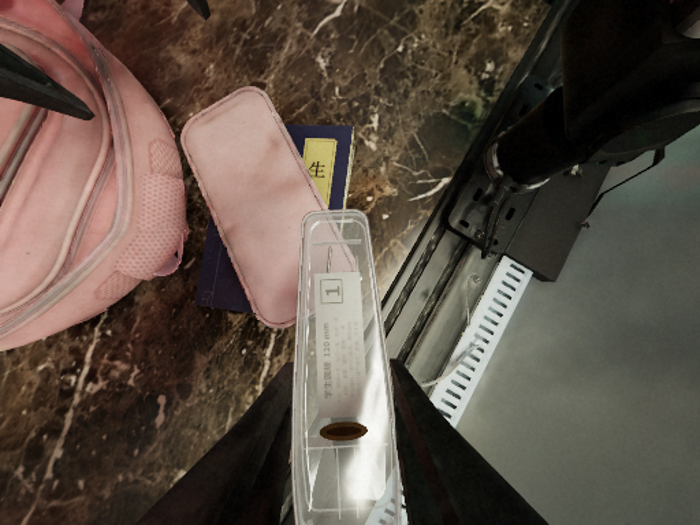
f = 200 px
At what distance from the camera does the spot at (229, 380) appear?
Maybe 20.6 centimeters.
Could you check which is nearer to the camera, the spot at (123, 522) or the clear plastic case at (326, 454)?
the clear plastic case at (326, 454)
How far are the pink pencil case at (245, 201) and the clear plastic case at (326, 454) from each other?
My estimate is 17.1 centimeters.
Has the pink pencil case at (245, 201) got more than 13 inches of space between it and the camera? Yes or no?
no
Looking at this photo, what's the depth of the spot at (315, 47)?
I'd estimate 23.4 centimeters.
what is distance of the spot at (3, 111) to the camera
The spot at (3, 111) sits about 16.4 centimeters away.
